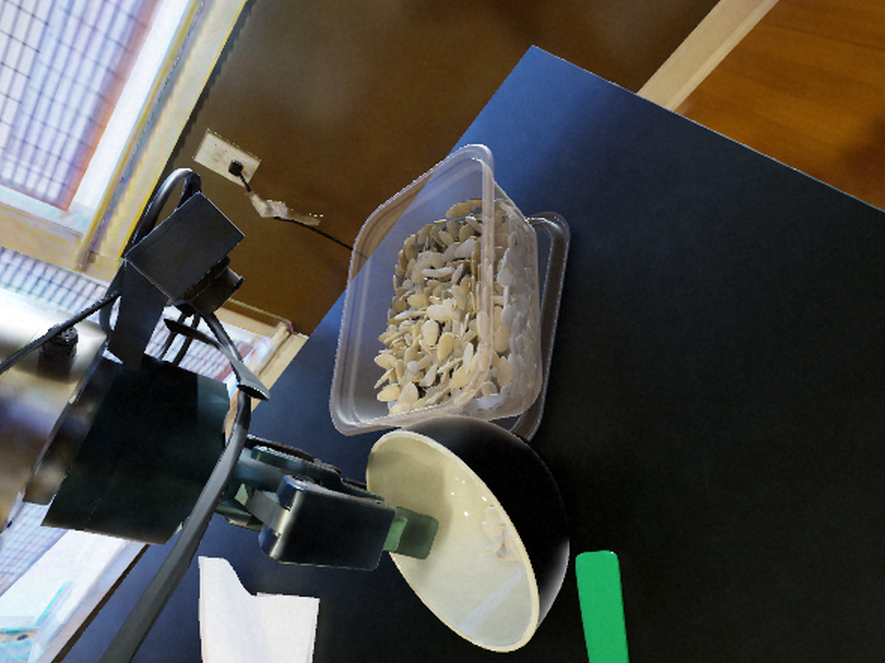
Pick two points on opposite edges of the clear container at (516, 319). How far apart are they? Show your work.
Real span ≈ 14.2 cm
Opposite edges: (345, 292), (539, 285)
Span in pixels = √((539 - 345)² + (292 - 285)²) = 194 px
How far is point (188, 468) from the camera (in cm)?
18.9
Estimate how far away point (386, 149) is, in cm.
107.2
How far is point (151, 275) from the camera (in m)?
0.165
